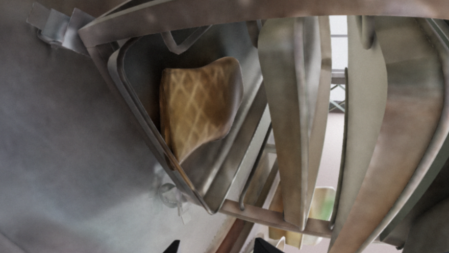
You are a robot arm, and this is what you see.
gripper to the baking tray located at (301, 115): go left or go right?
right
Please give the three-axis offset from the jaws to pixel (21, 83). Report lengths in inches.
left by 12.0 inches, then up by 3.4 inches, then forward by 8.1 inches
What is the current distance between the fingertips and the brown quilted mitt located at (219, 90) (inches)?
13.4 inches
